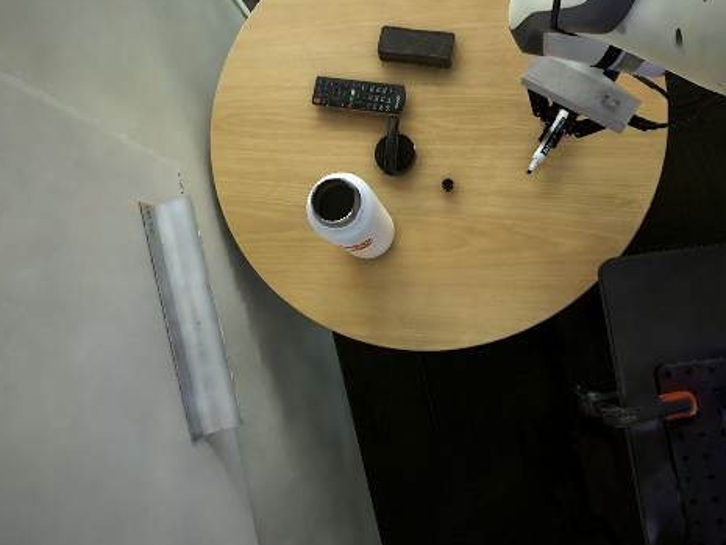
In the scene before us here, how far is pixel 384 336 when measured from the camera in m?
0.823

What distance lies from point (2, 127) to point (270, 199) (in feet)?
1.472

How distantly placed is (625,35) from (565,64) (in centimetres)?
28.6

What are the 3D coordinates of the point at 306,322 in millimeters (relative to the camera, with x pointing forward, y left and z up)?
(1285, 142, -127)

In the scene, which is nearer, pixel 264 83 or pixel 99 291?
pixel 99 291

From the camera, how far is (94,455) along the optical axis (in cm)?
46.9

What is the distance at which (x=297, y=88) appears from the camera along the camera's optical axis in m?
0.892

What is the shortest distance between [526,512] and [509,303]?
2.856ft

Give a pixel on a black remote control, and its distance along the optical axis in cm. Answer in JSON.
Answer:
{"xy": [328, 94], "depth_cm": 85.2}

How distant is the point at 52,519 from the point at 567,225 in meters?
0.731

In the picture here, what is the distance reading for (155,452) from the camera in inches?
21.66

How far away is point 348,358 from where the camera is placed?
59.20 inches

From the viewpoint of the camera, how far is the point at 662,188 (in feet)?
4.505

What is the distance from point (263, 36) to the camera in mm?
914

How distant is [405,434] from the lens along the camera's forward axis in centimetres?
145.3

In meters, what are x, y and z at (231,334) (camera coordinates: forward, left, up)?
(0.845, 0.218, -0.104)

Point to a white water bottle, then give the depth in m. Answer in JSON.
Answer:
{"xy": [356, 233], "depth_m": 0.642}

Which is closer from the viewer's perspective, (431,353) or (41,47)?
(41,47)
